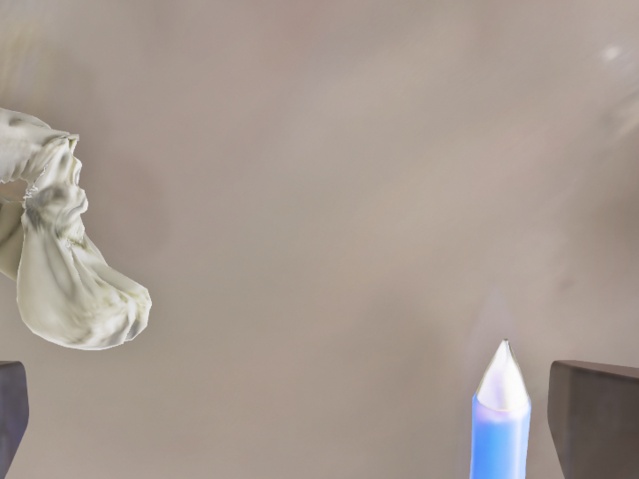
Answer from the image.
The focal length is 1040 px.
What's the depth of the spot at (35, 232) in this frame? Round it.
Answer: 0.21 m.
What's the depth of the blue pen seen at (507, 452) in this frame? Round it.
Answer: 0.24 m.
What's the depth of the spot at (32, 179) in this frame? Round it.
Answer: 0.20 m.
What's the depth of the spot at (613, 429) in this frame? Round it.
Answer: 0.13 m.
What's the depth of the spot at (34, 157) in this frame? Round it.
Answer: 0.20 m.
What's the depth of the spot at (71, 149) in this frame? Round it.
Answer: 0.21 m.
